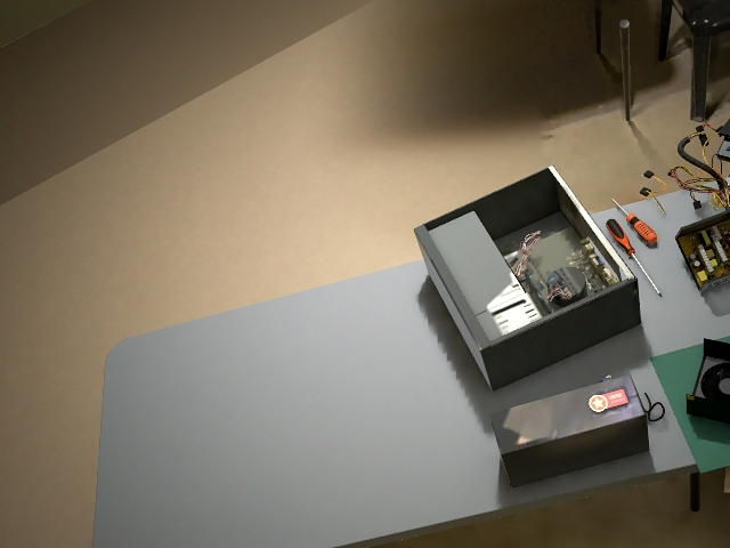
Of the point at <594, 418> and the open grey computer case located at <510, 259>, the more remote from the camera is the open grey computer case located at <510, 259>.
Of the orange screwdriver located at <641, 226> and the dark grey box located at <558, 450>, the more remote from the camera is the orange screwdriver.
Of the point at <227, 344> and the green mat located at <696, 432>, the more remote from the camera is the point at <227, 344>.
